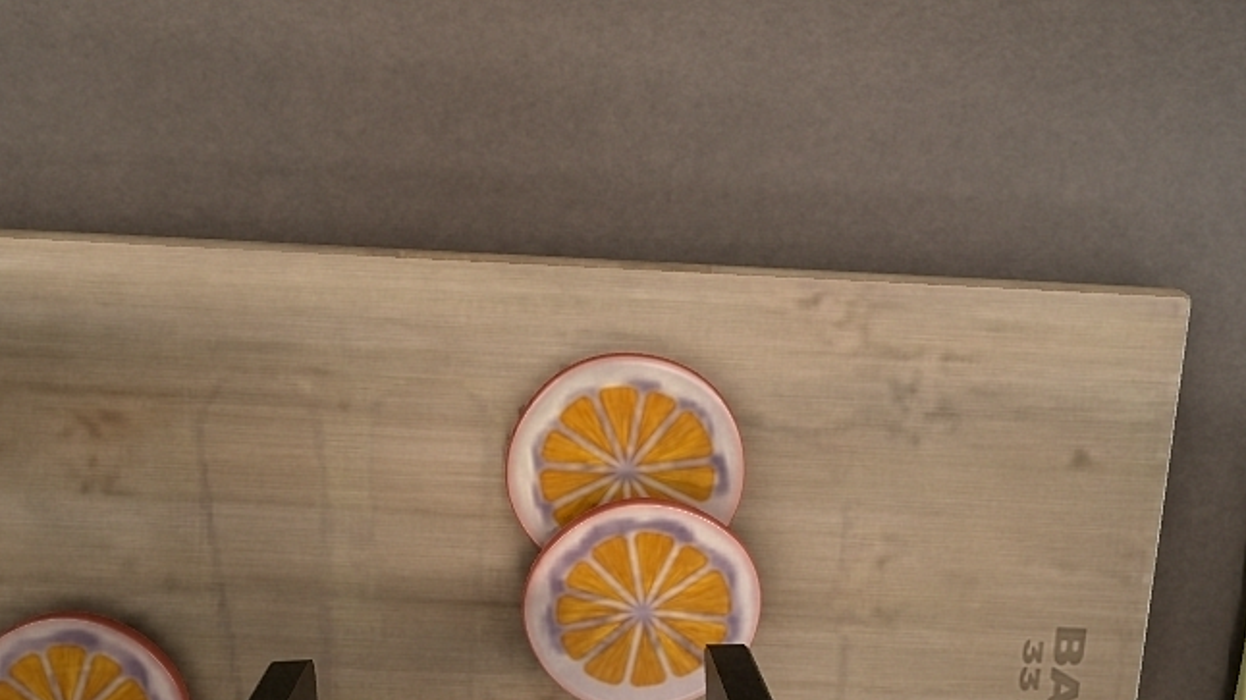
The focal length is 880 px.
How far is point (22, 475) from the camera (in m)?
0.209
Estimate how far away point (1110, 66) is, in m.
0.218
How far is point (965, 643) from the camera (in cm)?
21.6
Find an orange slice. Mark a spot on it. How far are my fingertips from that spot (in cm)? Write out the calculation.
Where the fingertips would meet: pixel (519, 690), depth ≈ 16.3 cm
Orange slice: pixel (637, 567), depth ≈ 20.4 cm
Ahead = object depth - fingertip depth = 20.4 - 16.3 = 4.1 cm
Right of the fingertips ≈ 2.7 cm
Down from the fingertips ≈ -1.3 cm
Straight-line distance = √(ahead² + right² + down²) = √(4.1² + 2.7² + (-1.3)²) = 5.1 cm
